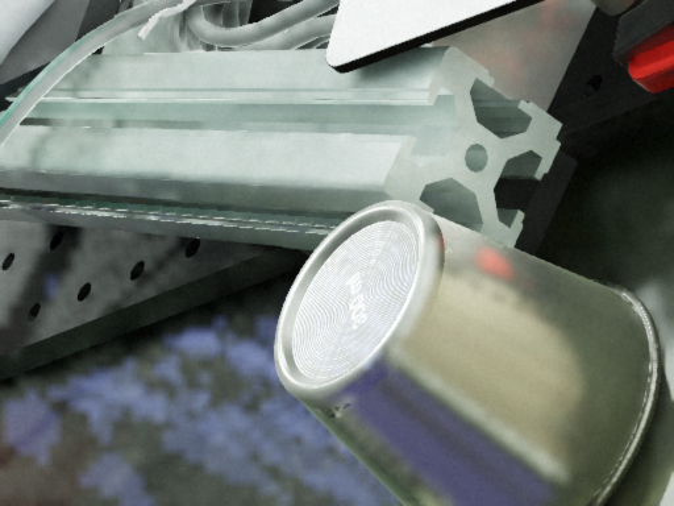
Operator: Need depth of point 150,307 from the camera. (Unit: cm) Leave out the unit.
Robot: 74.7
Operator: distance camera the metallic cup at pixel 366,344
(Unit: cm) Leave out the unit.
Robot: 55.6
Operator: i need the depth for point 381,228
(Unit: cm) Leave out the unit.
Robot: 57.4
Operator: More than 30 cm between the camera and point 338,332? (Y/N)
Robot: Y
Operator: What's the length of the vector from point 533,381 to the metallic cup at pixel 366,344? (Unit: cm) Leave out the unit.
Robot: 3.6
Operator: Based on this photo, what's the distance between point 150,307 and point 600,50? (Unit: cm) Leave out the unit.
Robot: 17.3
